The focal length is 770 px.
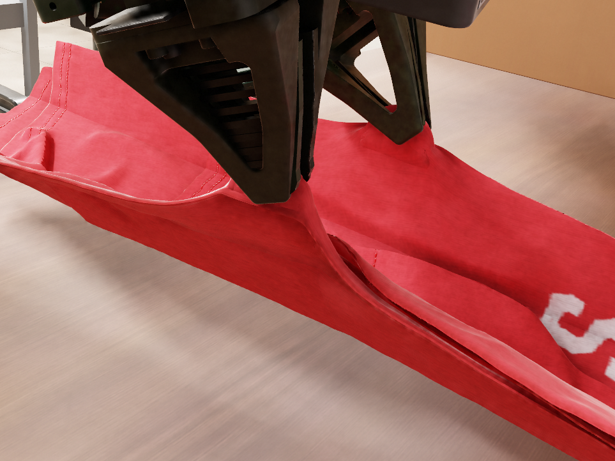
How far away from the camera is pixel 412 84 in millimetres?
357

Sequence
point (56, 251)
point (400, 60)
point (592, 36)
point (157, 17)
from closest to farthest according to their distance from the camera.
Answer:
1. point (157, 17)
2. point (400, 60)
3. point (56, 251)
4. point (592, 36)

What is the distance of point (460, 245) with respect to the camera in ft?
1.20

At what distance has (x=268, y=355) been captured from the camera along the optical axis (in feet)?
1.40

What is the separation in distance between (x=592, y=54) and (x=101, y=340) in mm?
846

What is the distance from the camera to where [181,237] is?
0.37m

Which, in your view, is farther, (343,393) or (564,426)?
(343,393)

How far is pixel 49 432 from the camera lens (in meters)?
0.36

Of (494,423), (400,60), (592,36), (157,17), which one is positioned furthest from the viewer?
(592,36)

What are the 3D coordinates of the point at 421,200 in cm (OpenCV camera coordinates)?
(5.6, -1.5, 37.5)

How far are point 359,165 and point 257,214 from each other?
0.319 feet

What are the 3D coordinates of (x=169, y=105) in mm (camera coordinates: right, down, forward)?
(-47, -43, 261)

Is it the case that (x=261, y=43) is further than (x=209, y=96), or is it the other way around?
(x=209, y=96)

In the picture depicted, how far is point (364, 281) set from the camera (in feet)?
0.98

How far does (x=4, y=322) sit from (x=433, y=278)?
24.1 centimetres

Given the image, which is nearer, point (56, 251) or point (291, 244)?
point (291, 244)

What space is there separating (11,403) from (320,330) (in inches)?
6.88

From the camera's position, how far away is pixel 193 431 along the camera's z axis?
0.37 meters

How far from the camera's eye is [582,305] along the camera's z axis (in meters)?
0.35

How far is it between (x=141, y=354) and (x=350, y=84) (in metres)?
0.18

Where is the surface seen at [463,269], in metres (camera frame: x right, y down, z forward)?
(0.075, 0.019, 0.370)

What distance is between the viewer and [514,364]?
251mm

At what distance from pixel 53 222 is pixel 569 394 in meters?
0.40
